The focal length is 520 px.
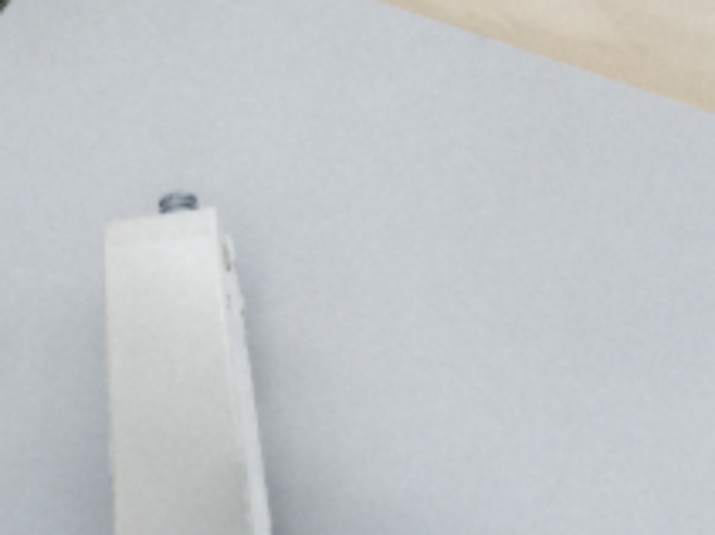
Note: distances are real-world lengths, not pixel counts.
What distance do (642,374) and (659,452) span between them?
2.5 cm

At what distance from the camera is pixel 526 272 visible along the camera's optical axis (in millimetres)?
200

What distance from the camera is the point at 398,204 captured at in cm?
20.2

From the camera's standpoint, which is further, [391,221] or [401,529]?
[391,221]

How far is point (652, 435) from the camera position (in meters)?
0.188

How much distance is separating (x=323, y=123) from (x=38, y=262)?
122mm

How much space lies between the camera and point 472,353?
0.188 m

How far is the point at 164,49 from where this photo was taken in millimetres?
210

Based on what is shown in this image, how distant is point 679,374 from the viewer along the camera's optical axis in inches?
7.72

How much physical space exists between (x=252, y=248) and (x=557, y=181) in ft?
0.393

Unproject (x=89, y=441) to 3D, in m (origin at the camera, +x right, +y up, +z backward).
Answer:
(-0.090, -0.057, -0.159)

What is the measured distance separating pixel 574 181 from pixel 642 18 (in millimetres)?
115

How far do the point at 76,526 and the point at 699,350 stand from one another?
0.214 metres

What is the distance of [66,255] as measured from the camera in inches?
6.94

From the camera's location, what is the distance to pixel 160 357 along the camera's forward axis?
0.103 metres

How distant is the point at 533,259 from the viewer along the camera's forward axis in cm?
20.2

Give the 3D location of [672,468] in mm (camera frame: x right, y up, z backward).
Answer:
(96, -64, -185)

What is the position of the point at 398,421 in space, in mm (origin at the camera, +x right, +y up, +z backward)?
(10, -50, -176)

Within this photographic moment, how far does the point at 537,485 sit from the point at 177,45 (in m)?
0.215
